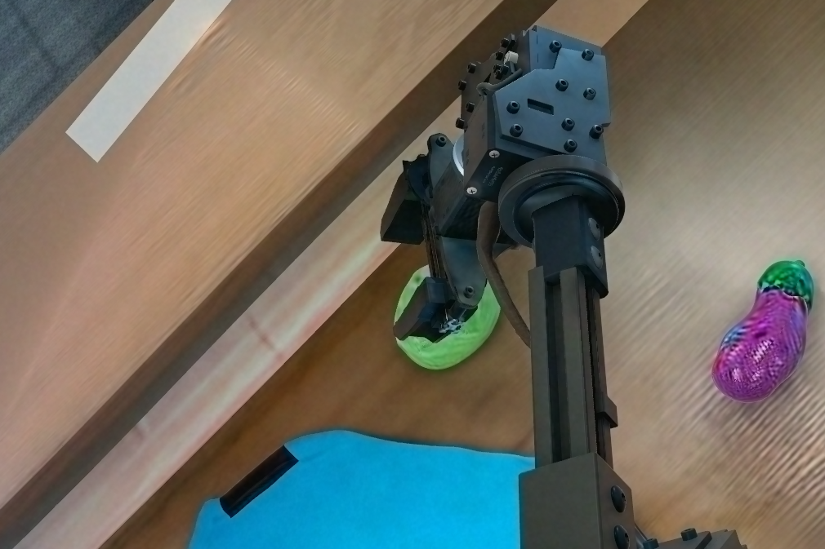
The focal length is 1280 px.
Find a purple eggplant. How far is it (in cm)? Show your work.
Pixel: (790, 294)
Endpoints: (731, 399), (809, 272)
Apparent span = sqrt((809 - 731)^2 + (399 - 272)^2) = 149 px
Actual span ≈ 7.1 cm
Depth = focal length * actual span / apparent span = 1280 * 7.1 / 149 = 61.0 cm
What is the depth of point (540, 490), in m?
0.41
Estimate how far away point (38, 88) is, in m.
2.22
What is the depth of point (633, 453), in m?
0.62
